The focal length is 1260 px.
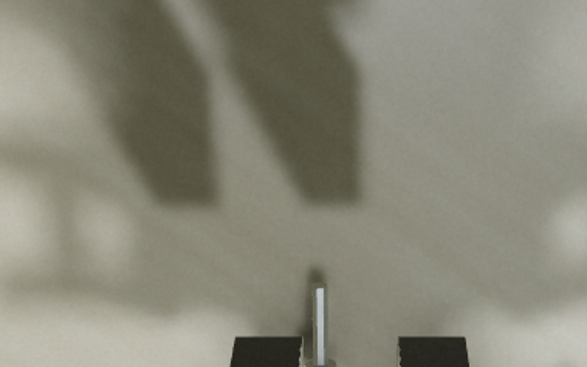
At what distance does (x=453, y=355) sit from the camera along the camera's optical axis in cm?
14.1

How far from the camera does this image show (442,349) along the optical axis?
0.143 m

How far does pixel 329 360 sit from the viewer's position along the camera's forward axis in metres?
0.173

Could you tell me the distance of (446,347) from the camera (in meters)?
0.143

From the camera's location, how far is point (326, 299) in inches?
6.62

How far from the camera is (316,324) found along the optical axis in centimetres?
16.9

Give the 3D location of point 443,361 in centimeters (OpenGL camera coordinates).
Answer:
(1.7, -2.0, -14.0)

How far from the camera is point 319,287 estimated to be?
0.549 ft

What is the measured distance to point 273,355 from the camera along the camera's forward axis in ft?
0.468

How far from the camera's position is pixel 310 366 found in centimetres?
17.1
